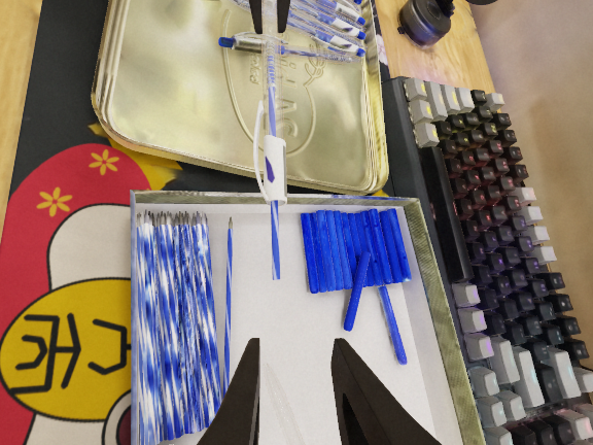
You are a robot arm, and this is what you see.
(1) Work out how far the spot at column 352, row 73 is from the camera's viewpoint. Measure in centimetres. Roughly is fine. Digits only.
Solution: 29
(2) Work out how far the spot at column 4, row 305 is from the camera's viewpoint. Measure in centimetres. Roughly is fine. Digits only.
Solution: 13
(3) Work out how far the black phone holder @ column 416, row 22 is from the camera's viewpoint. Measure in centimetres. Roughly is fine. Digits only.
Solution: 35
